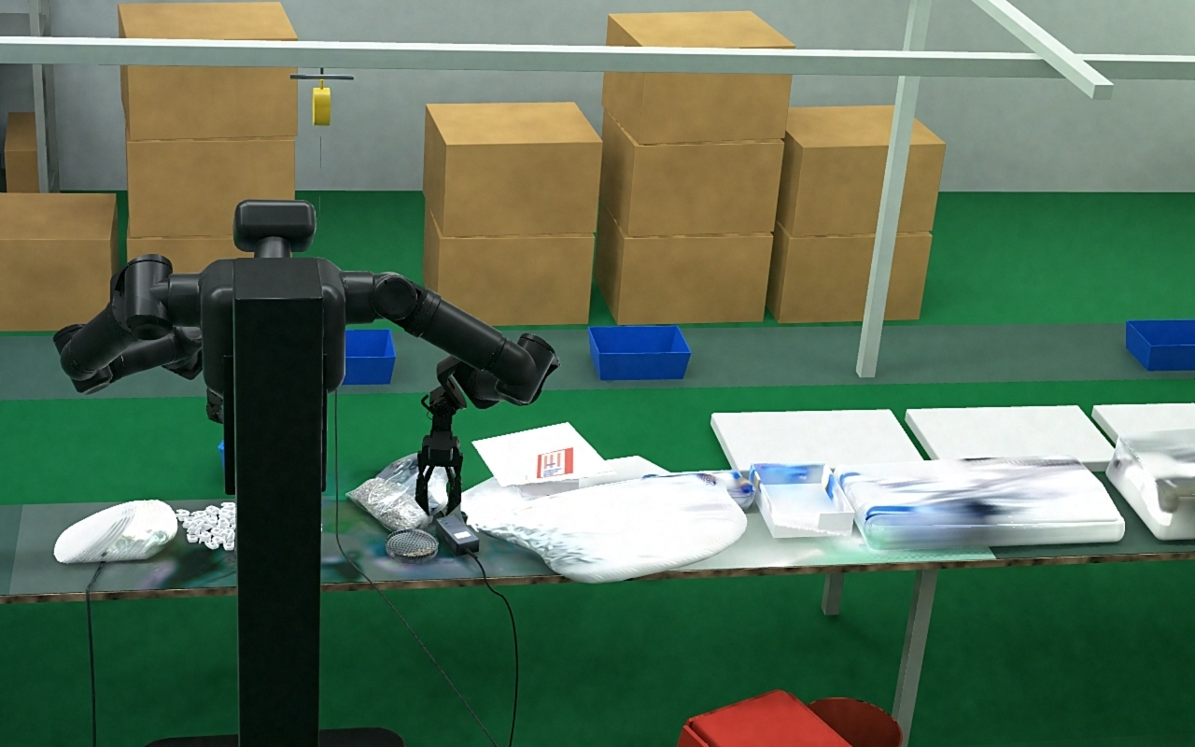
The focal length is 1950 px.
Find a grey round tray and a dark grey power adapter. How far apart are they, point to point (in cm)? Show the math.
Grey round tray: pixel (421, 542), depth ~ 416.1 cm
Dark grey power adapter: pixel (449, 528), depth ~ 418.8 cm
Gap across the image ~ 6.5 cm
Depth gap = 418.8 - 416.1 = 2.7 cm
Straight-line distance = sqrt(gap across the image**2 + depth gap**2) = sqrt(6.5**2 + 2.7**2) = 7.0 cm
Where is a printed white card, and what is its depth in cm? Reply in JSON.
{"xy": [526, 464], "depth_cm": 432.8}
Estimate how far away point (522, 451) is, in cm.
437.9
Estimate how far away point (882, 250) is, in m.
4.91
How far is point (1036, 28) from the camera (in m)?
4.01
